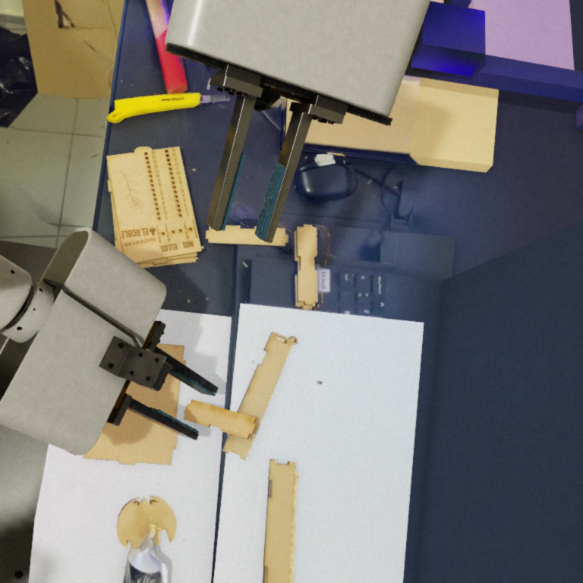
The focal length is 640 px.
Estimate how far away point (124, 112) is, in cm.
73.4
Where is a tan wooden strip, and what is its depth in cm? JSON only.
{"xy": [234, 427], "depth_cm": 60.0}
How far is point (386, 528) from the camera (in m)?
0.592
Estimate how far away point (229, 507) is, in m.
0.583
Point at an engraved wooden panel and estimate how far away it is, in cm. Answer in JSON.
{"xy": [143, 172], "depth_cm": 71.1}
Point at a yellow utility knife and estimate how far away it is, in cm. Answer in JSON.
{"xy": [196, 98], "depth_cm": 75.1}
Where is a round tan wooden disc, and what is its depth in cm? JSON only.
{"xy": [129, 529], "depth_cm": 59.3}
